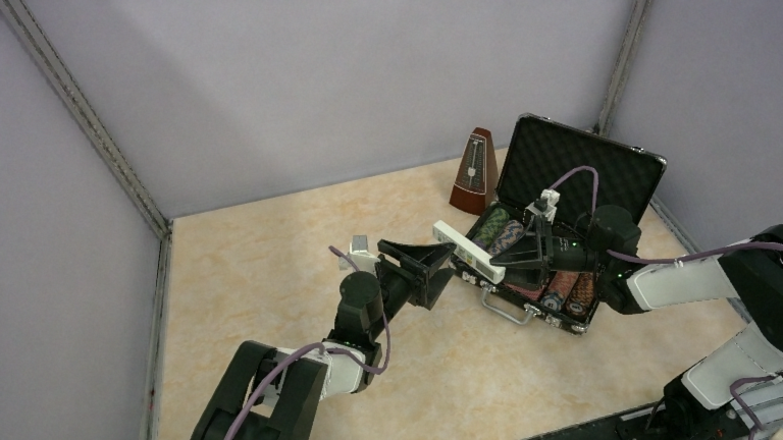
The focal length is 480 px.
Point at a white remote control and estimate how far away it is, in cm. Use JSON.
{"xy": [465, 245], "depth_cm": 80.8}
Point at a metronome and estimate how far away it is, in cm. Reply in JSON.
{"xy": [462, 201], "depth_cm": 113.0}
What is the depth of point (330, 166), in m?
1.246
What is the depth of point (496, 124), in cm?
127.4
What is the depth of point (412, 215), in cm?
115.3
